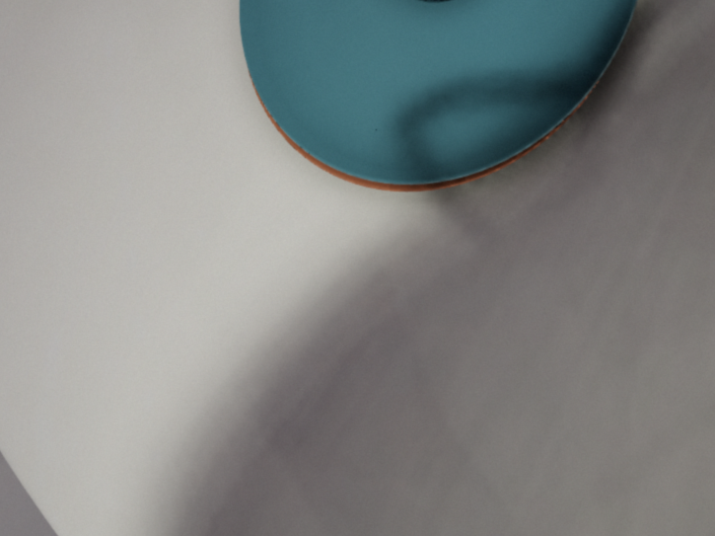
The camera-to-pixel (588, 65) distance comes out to 5.8in.
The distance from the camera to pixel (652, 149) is 6.0in.
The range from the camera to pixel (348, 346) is 7.1in.
